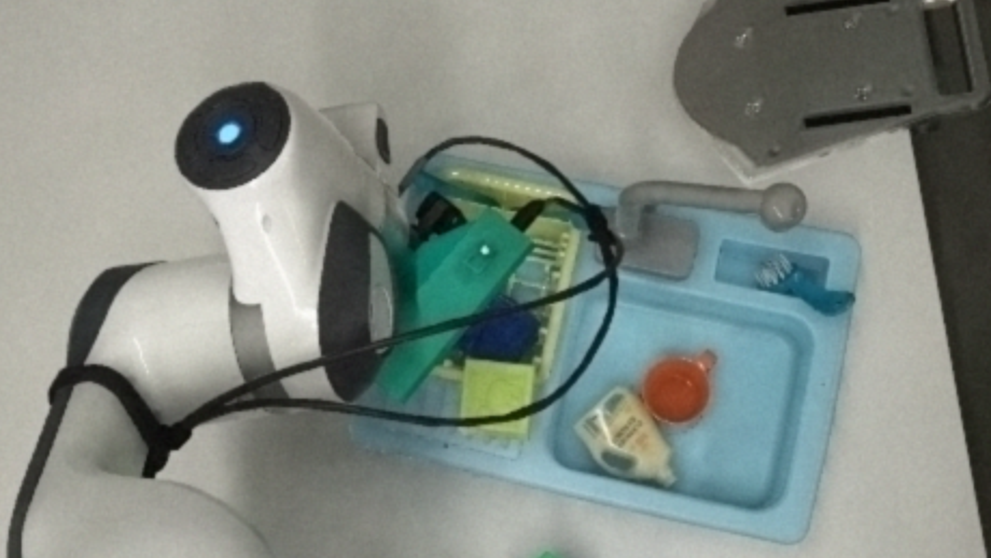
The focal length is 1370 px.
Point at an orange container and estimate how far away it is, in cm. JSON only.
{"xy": [671, 397], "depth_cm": 119.8}
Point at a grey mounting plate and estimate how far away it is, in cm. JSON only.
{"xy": [867, 78], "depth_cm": 125.6}
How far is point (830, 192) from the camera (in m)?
1.260
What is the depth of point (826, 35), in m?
1.268
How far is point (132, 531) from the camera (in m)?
0.552
